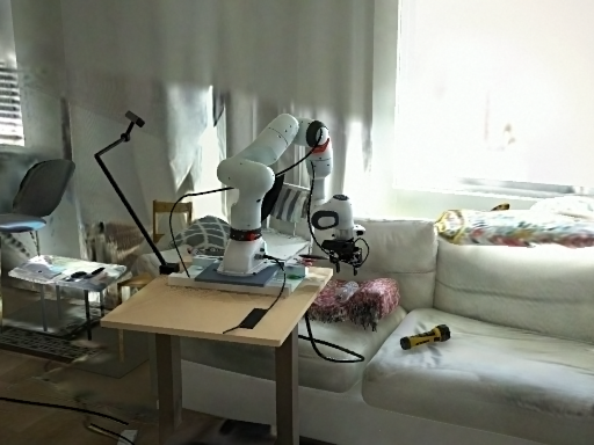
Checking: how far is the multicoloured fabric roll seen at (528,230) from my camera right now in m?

3.32 metres

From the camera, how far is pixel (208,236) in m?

3.82 metres

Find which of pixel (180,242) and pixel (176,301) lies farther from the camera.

Pixel (180,242)

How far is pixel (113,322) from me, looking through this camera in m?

2.64 metres

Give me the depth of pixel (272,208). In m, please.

3.71 metres

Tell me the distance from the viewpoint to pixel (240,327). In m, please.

2.58 metres

